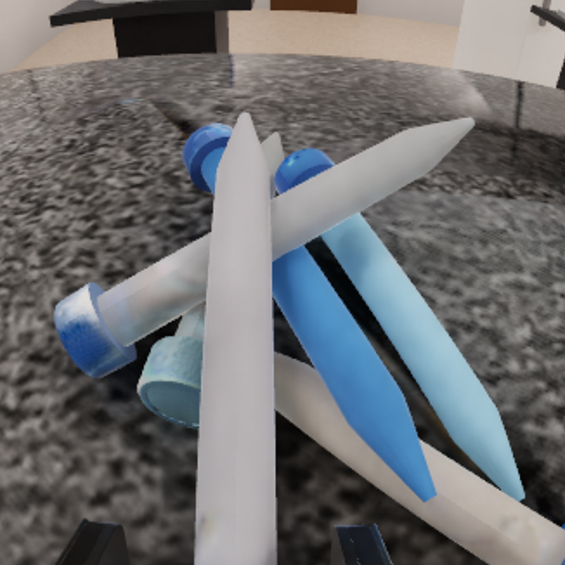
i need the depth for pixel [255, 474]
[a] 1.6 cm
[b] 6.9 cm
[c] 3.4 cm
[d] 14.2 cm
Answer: [b] 6.9 cm
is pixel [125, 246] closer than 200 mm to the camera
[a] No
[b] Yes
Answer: [b] Yes
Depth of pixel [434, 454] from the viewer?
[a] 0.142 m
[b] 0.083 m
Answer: [b] 0.083 m
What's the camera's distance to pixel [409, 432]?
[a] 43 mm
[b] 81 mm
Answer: [b] 81 mm
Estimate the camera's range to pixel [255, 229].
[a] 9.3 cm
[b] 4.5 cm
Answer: [a] 9.3 cm
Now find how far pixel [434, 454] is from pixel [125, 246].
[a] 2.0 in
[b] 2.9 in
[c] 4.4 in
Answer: [c] 4.4 in
